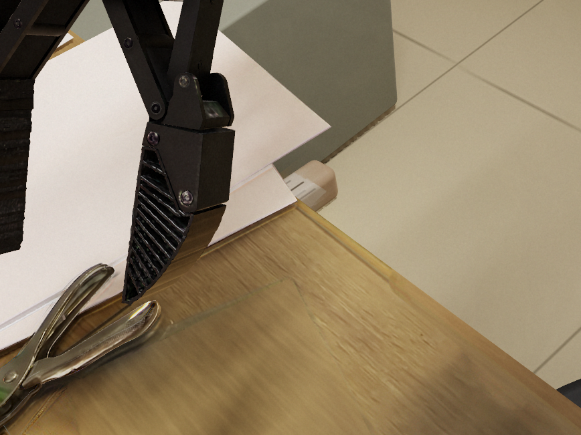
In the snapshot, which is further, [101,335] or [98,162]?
[98,162]

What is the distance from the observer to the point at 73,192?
0.558m

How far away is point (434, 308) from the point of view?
1.523 ft

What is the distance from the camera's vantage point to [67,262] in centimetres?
51.9

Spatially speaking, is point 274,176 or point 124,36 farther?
point 274,176

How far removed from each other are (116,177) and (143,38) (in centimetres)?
26.0

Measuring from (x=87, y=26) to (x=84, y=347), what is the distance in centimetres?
96.2

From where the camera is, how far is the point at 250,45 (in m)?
1.325

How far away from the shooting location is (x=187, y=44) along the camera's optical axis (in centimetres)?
30.5

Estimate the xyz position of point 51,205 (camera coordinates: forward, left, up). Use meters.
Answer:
(0.553, 0.155, 0.008)

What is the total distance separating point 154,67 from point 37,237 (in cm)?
25.8

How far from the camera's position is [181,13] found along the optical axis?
11.97 inches

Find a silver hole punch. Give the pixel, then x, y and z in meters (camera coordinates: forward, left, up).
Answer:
[1,407], at (0.457, 0.155, -0.102)

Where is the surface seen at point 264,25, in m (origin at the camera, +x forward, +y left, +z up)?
(1.324, 0.040, 0.297)

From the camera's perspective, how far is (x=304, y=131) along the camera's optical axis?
55.9 cm

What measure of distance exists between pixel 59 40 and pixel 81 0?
2.0 cm

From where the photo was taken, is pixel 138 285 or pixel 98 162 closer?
pixel 138 285

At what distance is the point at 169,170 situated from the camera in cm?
31.1
